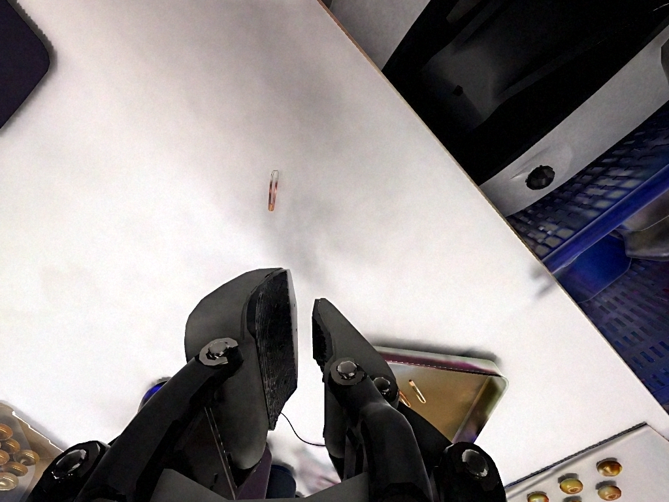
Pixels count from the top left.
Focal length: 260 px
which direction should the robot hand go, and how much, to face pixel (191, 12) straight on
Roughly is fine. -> left: 5cm / up: 12cm
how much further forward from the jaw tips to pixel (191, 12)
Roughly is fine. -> roughly 4cm
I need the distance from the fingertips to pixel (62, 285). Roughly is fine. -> roughly 17cm
